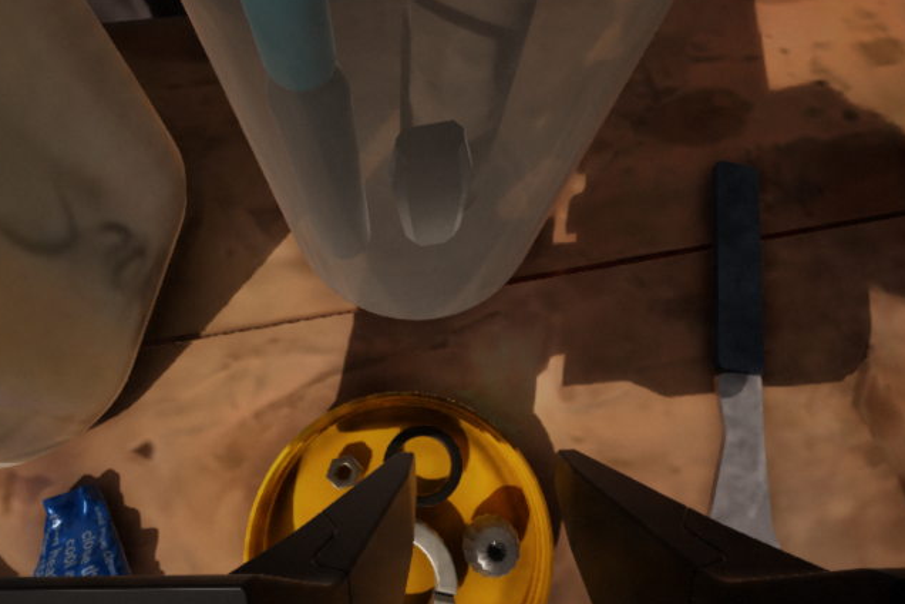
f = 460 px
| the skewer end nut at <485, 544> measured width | 0.018m |
